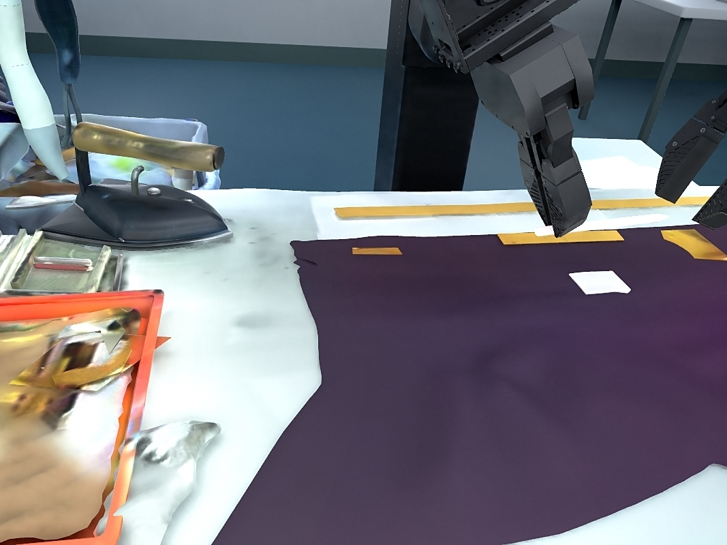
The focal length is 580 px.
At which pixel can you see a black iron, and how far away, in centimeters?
(152,211), 64.2 centimeters

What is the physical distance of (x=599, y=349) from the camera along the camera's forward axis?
0.552 meters

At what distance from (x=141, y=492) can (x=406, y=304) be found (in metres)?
0.309

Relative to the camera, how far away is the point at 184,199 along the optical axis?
666 mm

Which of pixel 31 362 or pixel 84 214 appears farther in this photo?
pixel 84 214

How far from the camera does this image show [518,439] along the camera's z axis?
1.470 feet

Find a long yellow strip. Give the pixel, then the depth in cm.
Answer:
(389, 211), 75.1 cm

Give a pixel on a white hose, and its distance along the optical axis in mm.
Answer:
(1,31), 593 mm

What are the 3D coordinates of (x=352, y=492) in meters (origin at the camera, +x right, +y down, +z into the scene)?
(-0.007, 0.155, 0.407)

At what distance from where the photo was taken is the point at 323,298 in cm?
59.1

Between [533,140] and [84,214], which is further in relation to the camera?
[84,214]

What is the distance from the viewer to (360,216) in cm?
73.4

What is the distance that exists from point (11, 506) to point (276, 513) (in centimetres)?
16.6

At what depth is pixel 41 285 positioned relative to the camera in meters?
0.574

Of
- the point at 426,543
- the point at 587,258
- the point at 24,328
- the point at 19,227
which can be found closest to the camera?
the point at 426,543

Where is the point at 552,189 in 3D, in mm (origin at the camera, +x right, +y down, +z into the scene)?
(156, -69, 473)

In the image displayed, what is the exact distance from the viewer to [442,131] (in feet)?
3.560

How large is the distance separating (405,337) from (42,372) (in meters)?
0.306

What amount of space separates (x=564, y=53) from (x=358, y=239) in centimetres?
35.1

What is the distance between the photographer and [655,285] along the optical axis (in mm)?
658
